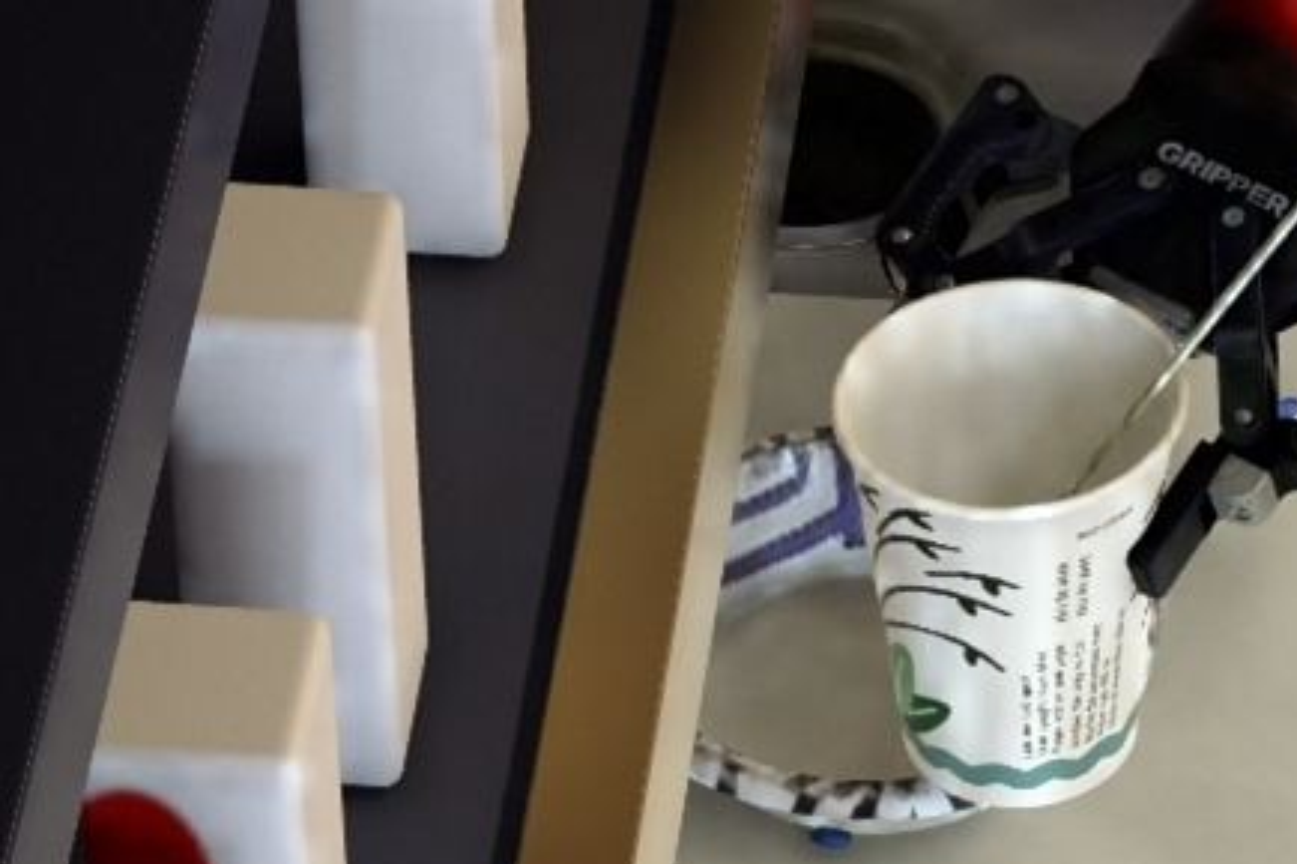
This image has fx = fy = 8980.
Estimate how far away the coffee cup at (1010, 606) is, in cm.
227.5
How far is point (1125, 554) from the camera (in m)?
2.22
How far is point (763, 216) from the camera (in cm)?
158.4
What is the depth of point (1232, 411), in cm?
223.1
